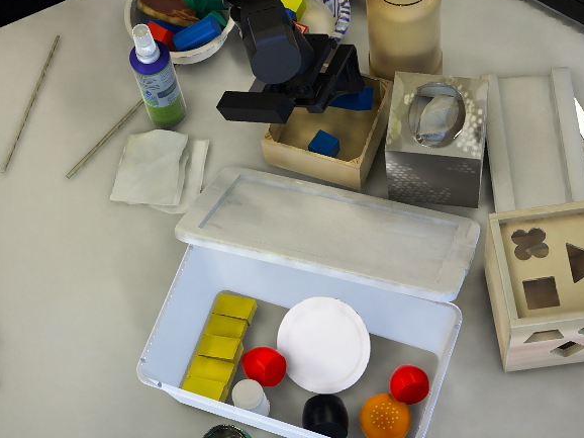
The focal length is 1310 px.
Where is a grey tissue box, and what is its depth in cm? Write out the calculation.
Position in the image: (423, 109)
Endpoints: (429, 203), (442, 75)
Size in pixels = sqrt((442 - 429)**2 + (203 - 75)**2) = 129 px
Actual size ~ 16.4 cm
Distance from the camera = focal length * actual size / size in pixels = 1310 * 16.4 / 129 = 166.5 cm
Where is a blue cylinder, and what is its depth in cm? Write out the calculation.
Position in the image: (191, 38)
Endpoints: (176, 46), (218, 23)
Size in pixels = sqrt((218 - 176)**2 + (46 - 23)**2) = 48 px
Actual size ~ 6.3 cm
Distance from the camera = focal length * actual size / size in pixels = 1310 * 6.3 / 48 = 171.9 cm
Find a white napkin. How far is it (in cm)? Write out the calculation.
Position in the image: (172, 168)
Endpoints: (119, 162), (202, 178)
Size in pixels = sqrt((202 - 119)**2 + (178 - 162)**2) = 85 px
Actual size ~ 11.4 cm
Distance from the camera = focal length * actual size / size in pixels = 1310 * 11.4 / 85 = 175.7 cm
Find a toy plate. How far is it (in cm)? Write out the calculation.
Position in the image: (330, 364)
Endpoints: (306, 299), (342, 390)
Size in pixels = sqrt((342 - 306)**2 + (390 - 299)**2) = 98 px
Actual size ~ 11.3 cm
Distance from the camera = focal length * actual size / size in pixels = 1310 * 11.3 / 98 = 151.1 cm
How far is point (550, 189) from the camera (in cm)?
161.2
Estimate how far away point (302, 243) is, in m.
1.512
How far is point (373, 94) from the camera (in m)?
1.687
